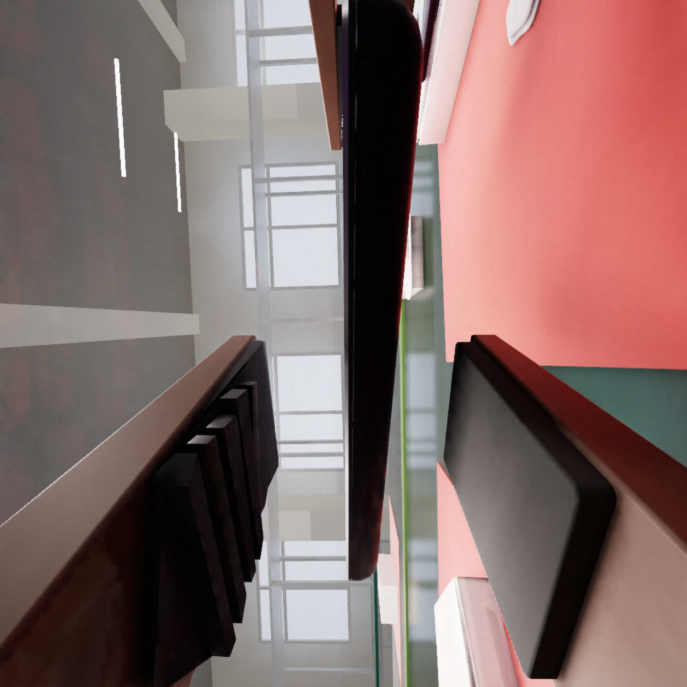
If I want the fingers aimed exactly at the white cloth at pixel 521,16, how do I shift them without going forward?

I'd say 10.7 centimetres right and 15.4 centimetres up.

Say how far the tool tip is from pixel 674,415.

About 14.2 centimetres from pixel 674,415.

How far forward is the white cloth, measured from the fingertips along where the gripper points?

The white cloth: 23.1 centimetres.

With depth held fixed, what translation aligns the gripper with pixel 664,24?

11.5 centimetres right and 10.1 centimetres up, roughly.

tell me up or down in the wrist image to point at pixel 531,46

It's up.

